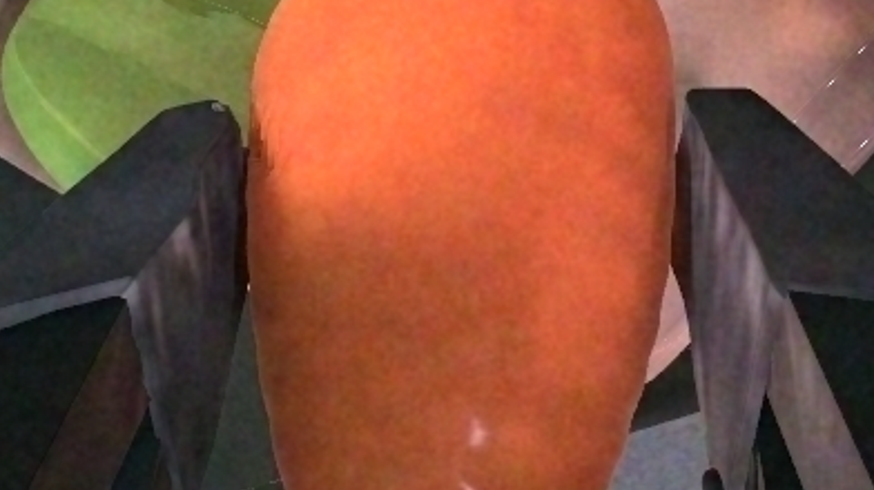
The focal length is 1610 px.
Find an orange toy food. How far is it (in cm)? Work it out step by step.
Location: (507, 119)
Edge pixels: (247, 266), (668, 266)
Size in the image = 668 - 247 = 421 px
Actual size ≈ 3.0 cm
Depth = focal length * actual size / size in the image = 1610 * 3.0 / 421 = 11.5 cm
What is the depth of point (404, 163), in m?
0.108
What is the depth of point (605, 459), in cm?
11.1
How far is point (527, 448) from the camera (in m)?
0.105
